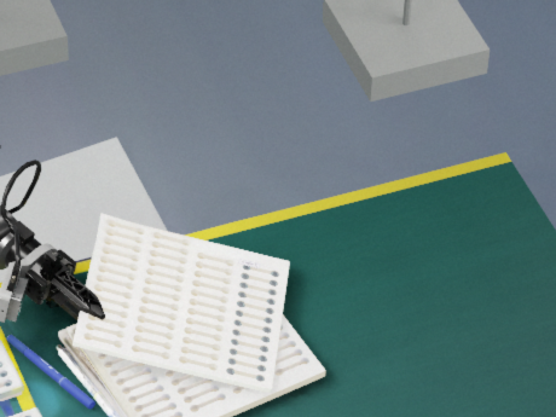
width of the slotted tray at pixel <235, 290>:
0.24 metres
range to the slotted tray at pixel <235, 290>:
2.83 metres
